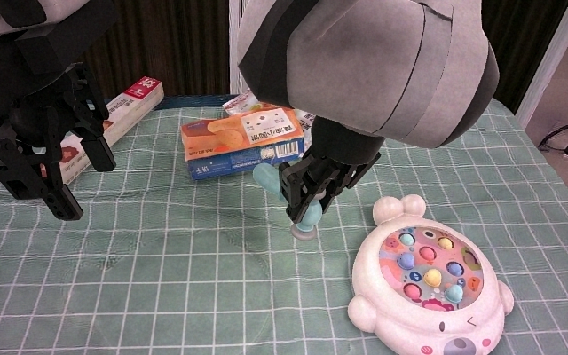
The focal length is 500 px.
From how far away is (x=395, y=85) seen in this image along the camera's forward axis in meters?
0.317

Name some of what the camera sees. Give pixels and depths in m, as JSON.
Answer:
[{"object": "white mole toy", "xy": [428, 291], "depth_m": 0.644}]

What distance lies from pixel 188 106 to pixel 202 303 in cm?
46.1

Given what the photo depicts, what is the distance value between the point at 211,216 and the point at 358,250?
0.232 m

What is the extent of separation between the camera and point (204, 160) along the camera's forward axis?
81.2cm

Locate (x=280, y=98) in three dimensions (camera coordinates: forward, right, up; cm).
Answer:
(33.8, -0.3, 5.4)

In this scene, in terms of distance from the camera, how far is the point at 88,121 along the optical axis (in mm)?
452

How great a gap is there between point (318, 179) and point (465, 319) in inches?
10.67

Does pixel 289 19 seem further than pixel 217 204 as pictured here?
No

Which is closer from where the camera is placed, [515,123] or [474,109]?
[474,109]

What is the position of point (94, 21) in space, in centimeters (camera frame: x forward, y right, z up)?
(37.2, -14.2, 11.7)

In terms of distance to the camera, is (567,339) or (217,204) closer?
(567,339)

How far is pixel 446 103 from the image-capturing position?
322mm

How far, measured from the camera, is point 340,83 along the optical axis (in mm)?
319

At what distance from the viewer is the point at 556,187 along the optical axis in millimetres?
879

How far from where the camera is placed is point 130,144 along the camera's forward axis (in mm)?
886

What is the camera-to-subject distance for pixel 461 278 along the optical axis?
66.3cm

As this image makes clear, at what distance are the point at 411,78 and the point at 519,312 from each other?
1.669 feet
